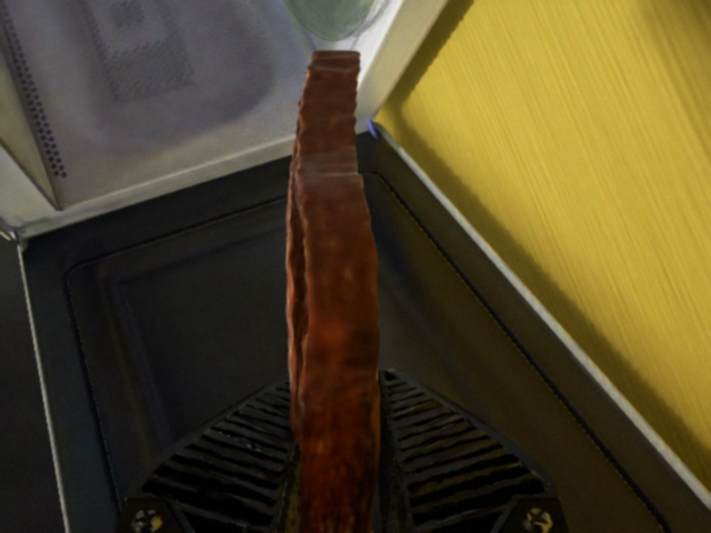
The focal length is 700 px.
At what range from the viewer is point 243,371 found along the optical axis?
337mm

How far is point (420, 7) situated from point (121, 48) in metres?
0.218

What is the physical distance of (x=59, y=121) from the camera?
1.358 feet

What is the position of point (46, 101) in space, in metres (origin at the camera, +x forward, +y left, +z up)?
(0.413, 0.184, 0.098)

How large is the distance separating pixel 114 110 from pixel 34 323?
14.9 cm

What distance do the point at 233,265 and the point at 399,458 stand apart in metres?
0.280

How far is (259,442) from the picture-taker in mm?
126

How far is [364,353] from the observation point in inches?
4.91

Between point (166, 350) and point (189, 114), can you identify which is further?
point (189, 114)

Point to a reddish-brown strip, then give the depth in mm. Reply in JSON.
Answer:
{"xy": [337, 302], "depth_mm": 127}

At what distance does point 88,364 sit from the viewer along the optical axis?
34.4 cm

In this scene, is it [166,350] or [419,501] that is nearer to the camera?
[419,501]

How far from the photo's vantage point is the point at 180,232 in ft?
1.351

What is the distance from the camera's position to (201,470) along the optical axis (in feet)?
0.386

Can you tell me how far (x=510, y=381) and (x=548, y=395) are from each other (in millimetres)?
18

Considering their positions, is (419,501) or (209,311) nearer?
(419,501)

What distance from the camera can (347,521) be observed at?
5.04 inches

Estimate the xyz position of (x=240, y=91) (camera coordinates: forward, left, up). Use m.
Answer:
(0.456, 0.075, 0.115)
